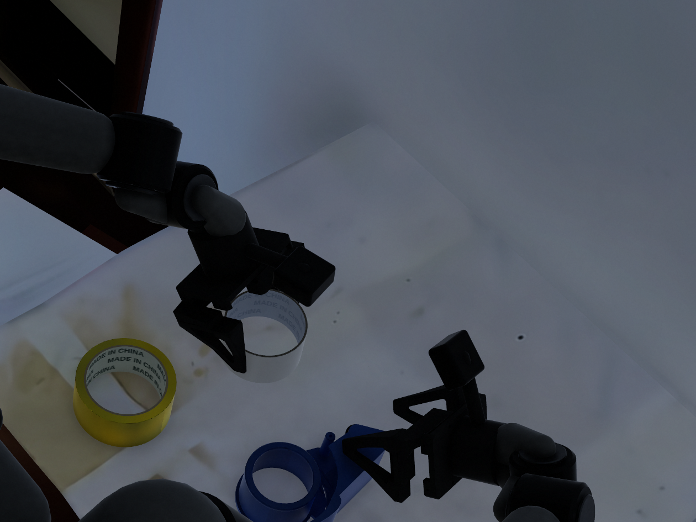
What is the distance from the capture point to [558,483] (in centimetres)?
120.8

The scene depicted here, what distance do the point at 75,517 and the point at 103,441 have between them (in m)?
0.530

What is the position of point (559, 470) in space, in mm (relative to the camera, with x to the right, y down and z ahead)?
(181, 179, 1246)

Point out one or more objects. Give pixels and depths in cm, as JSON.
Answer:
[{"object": "yellow tape roll", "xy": [107, 423], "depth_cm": 136.9}]

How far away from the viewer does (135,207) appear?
4.058ft

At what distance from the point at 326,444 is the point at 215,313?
183mm

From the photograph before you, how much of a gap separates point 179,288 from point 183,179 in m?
0.133

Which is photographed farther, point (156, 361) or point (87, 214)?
point (87, 214)

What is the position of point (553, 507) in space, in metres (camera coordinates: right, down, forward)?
(0.168, 0.201, 1.190)

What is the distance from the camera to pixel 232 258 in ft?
4.343

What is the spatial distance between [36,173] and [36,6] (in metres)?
0.249

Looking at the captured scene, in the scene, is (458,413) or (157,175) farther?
(458,413)

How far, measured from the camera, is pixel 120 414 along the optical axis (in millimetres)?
1370

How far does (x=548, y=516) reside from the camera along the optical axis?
117.0 centimetres

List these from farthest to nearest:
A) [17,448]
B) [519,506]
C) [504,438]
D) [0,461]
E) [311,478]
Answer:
1. [17,448]
2. [311,478]
3. [504,438]
4. [519,506]
5. [0,461]

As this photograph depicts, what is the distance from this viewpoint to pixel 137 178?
3.981ft

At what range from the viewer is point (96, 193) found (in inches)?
86.99

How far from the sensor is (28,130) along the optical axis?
118.4cm
